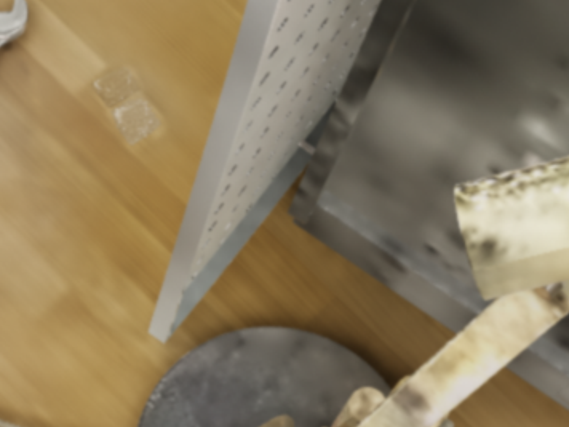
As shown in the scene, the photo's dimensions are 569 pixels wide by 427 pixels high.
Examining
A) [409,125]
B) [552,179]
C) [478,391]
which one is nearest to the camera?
[552,179]

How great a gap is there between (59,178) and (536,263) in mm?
489

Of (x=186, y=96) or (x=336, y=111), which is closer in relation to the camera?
(x=336, y=111)

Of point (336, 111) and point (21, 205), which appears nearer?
point (336, 111)

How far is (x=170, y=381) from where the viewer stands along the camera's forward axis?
1.005 metres

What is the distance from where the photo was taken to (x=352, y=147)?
37.94 inches

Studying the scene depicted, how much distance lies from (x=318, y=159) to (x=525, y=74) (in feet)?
0.596

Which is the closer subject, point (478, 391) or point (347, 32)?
point (347, 32)

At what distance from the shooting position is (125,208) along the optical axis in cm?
105.3

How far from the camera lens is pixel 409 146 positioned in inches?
36.47

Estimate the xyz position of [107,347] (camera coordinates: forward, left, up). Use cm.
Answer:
(102.2, 9.5, -7.2)

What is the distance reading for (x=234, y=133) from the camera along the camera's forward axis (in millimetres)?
762

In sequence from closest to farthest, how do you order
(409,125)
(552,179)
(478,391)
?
1. (552,179)
2. (409,125)
3. (478,391)

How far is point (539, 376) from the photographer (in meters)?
1.028

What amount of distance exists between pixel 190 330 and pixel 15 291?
0.096 metres

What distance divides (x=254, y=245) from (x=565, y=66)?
1.012ft

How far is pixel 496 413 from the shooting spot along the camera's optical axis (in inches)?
40.95

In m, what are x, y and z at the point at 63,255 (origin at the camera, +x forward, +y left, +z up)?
(1.038, 0.120, -0.023)

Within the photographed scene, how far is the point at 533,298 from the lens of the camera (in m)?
0.674

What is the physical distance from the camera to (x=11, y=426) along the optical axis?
985 millimetres

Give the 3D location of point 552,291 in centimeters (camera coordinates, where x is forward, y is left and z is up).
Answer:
(65.0, -9.2, -2.7)

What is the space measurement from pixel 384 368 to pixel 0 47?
281mm

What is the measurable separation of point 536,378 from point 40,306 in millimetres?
272
